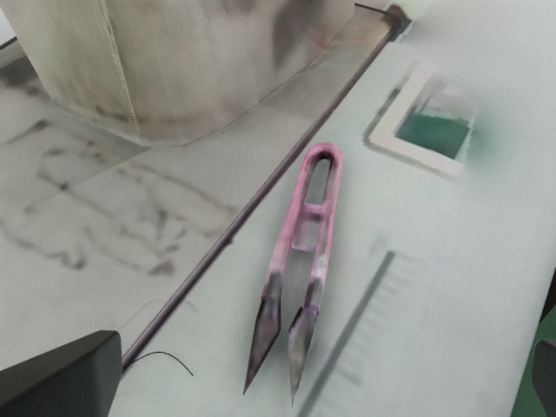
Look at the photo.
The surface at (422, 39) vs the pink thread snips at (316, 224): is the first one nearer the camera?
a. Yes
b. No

b

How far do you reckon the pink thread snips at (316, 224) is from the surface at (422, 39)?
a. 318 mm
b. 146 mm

b

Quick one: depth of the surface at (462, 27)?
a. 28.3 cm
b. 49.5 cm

a

